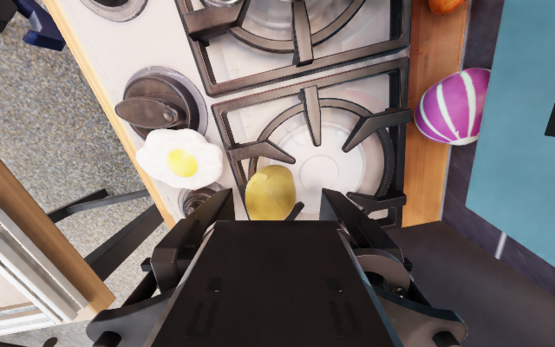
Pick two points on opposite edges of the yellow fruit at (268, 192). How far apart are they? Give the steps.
Real size ≈ 3.2 cm
Edges: (245, 192), (296, 192)
Apparent size = 296 - 245 = 51 px
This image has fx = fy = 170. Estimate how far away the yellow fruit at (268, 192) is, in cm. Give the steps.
Depth = focal length · real size / apparent size = 170 · 3.2 / 51 = 10.7 cm
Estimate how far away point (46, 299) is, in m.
0.177
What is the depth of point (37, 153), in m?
0.673
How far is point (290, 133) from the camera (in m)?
0.129
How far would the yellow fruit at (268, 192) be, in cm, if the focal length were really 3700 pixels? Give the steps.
Depth = focal length · real size / apparent size = 3700 · 3.2 / 51 = 232.2 cm
